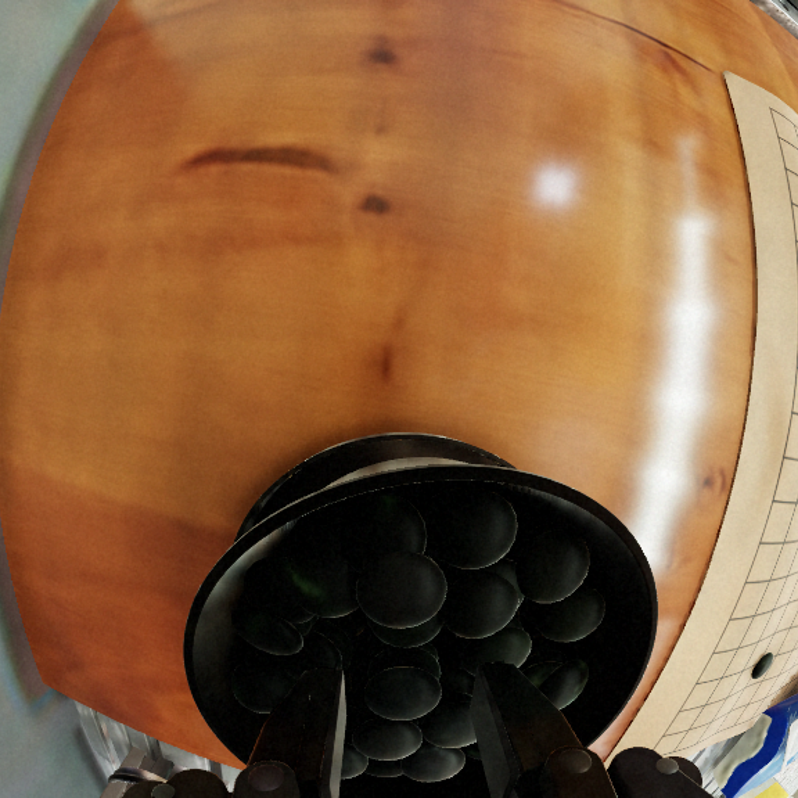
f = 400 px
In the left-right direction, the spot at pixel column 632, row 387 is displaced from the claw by 8.9 centimetres right.
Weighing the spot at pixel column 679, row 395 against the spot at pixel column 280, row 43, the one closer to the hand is the spot at pixel column 679, row 395.
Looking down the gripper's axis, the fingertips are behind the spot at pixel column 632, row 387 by 5.3 centimetres.
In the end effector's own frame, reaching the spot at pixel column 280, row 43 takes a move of 5.0 centimetres left, 22.1 centimetres up and 5.3 centimetres forward.
